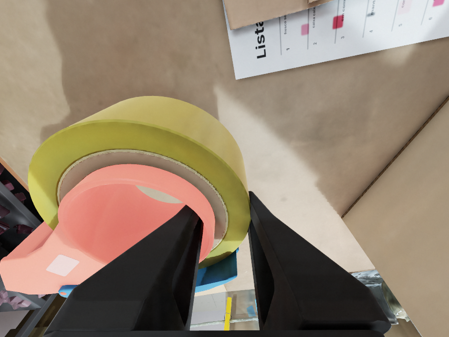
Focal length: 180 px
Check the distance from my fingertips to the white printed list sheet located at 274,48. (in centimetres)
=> About 12.9 cm straight-line.
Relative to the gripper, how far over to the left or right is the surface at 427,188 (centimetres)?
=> For the surface at 427,188: 19.1 cm to the right.
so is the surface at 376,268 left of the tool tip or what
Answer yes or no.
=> No.
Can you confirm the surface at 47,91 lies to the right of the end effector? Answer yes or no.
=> No.
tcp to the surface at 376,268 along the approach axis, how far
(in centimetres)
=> Still 1.8 cm.
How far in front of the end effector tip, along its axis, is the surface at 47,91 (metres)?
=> Something like 0.090 m.
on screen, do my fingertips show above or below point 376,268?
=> In the picture, the fingertips are above point 376,268.
